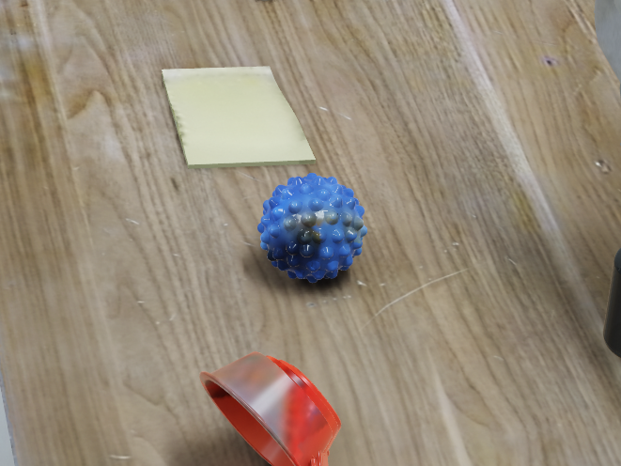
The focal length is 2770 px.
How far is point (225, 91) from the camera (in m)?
1.776
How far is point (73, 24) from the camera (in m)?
1.843
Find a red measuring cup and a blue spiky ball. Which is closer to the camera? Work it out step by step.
Red measuring cup: at (286, 400), depth ≈ 140.2 cm
Blue spiky ball: at (309, 240), depth ≈ 157.2 cm
Compare the depths: 140.2 < 157.2
Closer: red measuring cup
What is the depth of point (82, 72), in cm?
179.2
